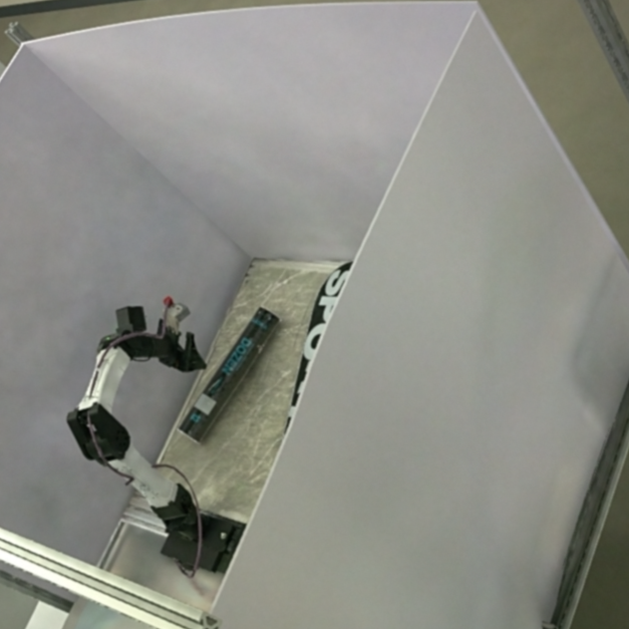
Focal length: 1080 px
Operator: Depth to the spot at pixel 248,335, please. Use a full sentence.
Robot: In this image, the depth of the spot at pixel 248,335 is roughly 2.82 m.
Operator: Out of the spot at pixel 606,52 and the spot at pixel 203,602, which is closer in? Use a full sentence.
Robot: Comparing how far the spot at pixel 606,52 and the spot at pixel 203,602 are from the camera, the nearer is the spot at pixel 606,52.
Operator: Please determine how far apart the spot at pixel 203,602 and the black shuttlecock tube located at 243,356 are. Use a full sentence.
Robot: As the crow flies, the spot at pixel 203,602 to the black shuttlecock tube located at 243,356 is 0.64 m.
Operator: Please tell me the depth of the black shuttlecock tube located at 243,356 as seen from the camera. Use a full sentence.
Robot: Relative to the camera, the black shuttlecock tube located at 243,356 sits at a depth of 2.81 m.
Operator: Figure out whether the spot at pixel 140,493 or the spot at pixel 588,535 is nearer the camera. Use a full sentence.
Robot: Of the spot at pixel 588,535 and the spot at pixel 140,493, the camera is closer to the spot at pixel 588,535.
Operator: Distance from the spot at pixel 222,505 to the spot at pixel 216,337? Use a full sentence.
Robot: The spot at pixel 222,505 lies at a distance from the spot at pixel 216,337 of about 0.52 m.
